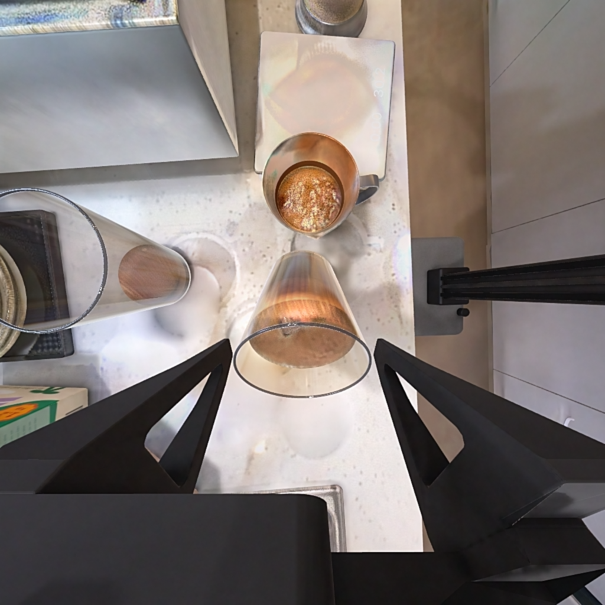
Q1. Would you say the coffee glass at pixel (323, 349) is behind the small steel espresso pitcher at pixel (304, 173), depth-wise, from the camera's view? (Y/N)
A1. N

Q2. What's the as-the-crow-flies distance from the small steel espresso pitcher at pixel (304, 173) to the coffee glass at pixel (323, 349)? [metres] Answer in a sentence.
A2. They're about 0.147m apart.

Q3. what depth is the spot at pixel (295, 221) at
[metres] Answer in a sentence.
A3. The depth is 0.162m.

